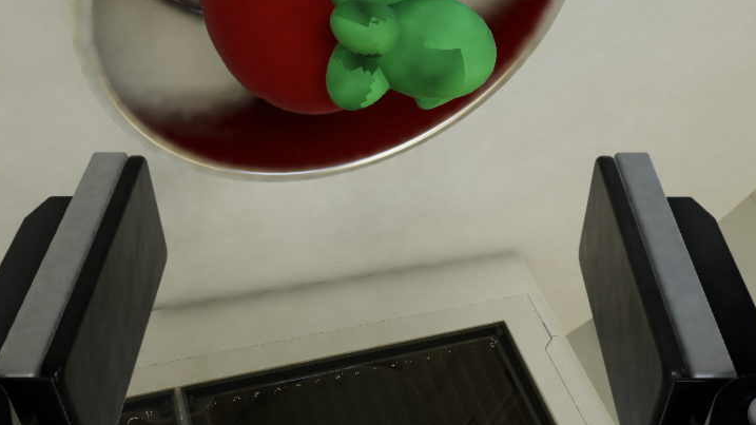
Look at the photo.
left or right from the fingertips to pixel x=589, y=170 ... Right.
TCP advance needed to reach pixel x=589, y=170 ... 11.3 in.
